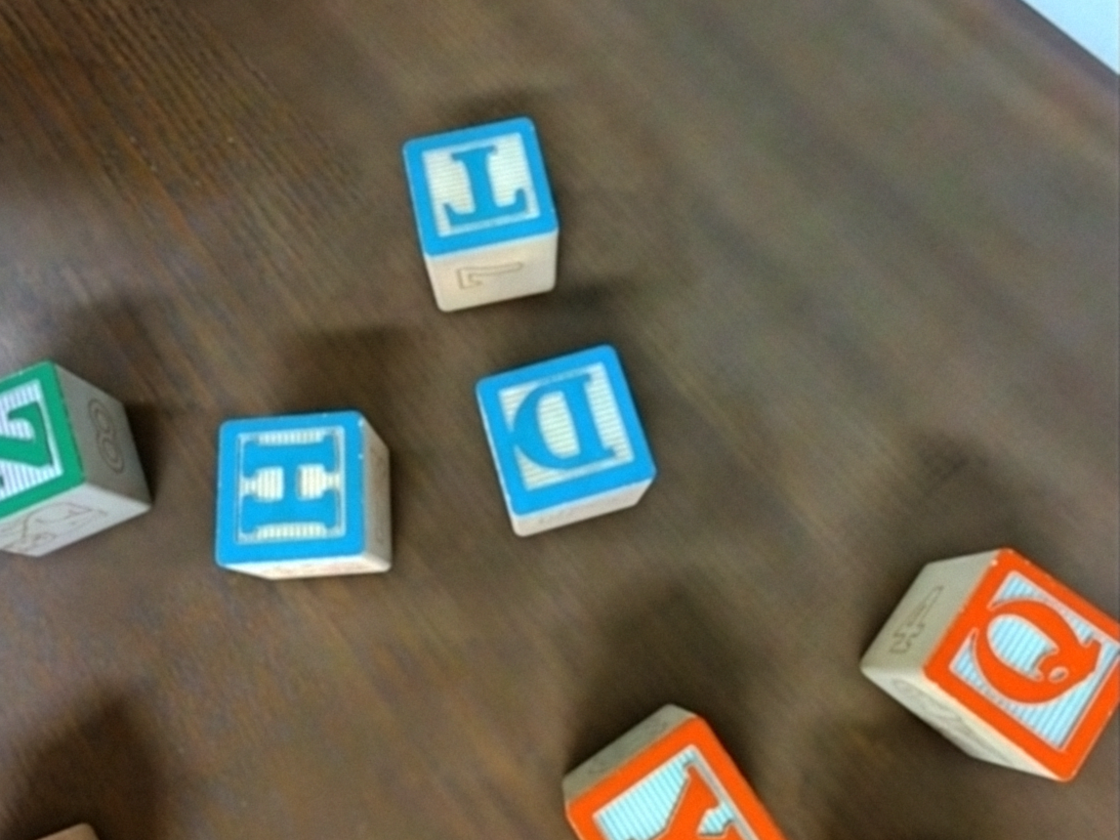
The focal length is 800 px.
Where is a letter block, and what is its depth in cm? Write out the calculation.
Position in the image: (544, 464)
Endpoints: (495, 460), (637, 419)
Apparent size = √((637 − 495)² + (460 − 419)²) = 148 px
Physical size ≈ 3.0 cm
Depth = focal length × physical size ÷ apparent size = 800 × 3.0 ÷ 148 = 16.2 cm
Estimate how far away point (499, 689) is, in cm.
17.5
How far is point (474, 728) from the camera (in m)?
0.173
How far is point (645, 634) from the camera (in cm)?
17.7
